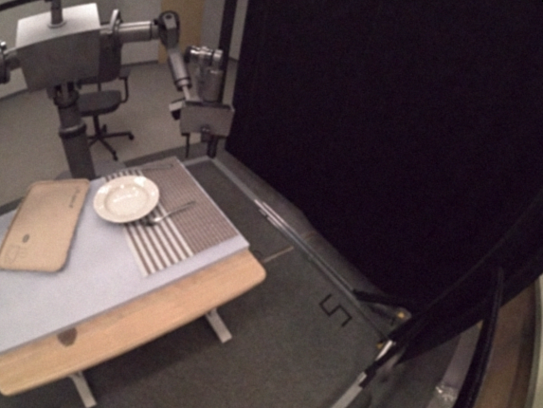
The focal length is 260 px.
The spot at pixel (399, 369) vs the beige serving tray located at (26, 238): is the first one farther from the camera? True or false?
true
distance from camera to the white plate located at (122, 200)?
Looks like 711 mm.
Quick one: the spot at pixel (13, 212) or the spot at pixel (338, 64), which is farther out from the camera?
The farther one is the spot at pixel (338, 64).
